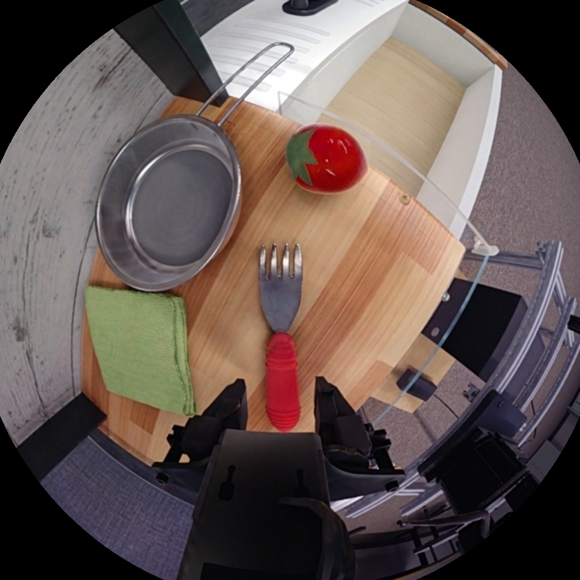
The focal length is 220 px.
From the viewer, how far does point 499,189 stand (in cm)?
56.6

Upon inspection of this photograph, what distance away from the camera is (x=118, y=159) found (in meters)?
0.086

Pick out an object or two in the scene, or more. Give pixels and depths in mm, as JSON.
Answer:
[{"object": "folded cloth", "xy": [144, 331], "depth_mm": 128}, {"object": "silver metal pan", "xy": [169, 192], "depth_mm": 116}, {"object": "fork", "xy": [279, 302], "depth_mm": 128}, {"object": "red strawberry", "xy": [316, 156], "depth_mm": 81}]

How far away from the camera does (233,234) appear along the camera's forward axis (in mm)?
123

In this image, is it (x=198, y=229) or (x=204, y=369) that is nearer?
(x=198, y=229)

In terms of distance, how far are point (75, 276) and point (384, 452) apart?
22.5 centimetres

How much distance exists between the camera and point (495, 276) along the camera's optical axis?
0.642m

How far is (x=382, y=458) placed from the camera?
63 mm

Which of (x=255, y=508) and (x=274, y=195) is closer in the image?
(x=255, y=508)

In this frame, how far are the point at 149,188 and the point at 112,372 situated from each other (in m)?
0.155

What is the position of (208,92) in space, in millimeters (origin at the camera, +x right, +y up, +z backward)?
(-50, 121, -87)

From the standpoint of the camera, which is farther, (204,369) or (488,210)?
(488,210)

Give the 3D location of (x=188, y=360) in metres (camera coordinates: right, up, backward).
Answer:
(-0.072, -0.050, -0.138)

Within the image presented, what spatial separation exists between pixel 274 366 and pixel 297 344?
21mm

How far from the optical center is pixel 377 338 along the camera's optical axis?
13.4cm

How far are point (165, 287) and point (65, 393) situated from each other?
0.704 feet

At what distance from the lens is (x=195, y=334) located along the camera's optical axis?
136 millimetres

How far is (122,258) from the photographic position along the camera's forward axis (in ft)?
0.347
